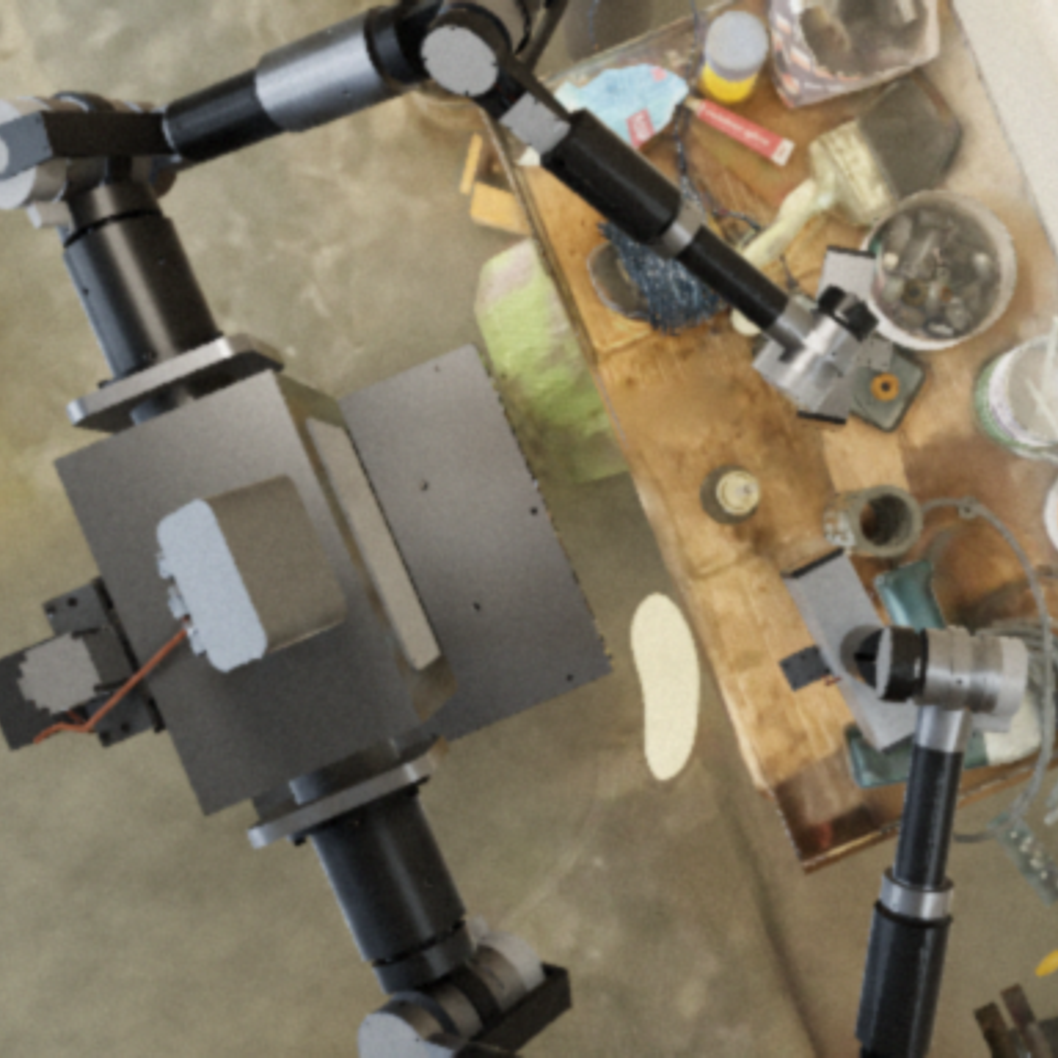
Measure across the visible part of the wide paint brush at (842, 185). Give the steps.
Physical size: about 9.5 cm
Endpoints: (811, 143), (867, 219)
Size in pixels = sqrt((867 - 811)^2 + (219 - 143)^2) = 94 px
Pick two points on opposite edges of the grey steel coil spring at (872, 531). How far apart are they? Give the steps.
Physical size: about 5.9 cm
Endpoints: (872, 488), (872, 555)
Size in pixels = 555 - 488 = 67 px
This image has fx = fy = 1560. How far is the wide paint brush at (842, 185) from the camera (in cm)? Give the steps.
Distance = focal length * physical size / size in pixels = 1560 * 9.5 / 94 = 157.7 cm
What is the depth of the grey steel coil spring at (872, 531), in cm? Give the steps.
Distance = focal length * physical size / size in pixels = 1560 * 5.9 / 67 = 137.4 cm
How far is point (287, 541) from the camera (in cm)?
102.3
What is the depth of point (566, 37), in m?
2.464
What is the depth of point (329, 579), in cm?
103.7
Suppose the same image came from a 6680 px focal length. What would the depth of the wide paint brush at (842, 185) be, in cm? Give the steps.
Distance = focal length * physical size / size in pixels = 6680 * 9.5 / 94 = 675.1 cm
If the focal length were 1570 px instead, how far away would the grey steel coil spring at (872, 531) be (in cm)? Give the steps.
Distance = focal length * physical size / size in pixels = 1570 * 5.9 / 67 = 138.3 cm
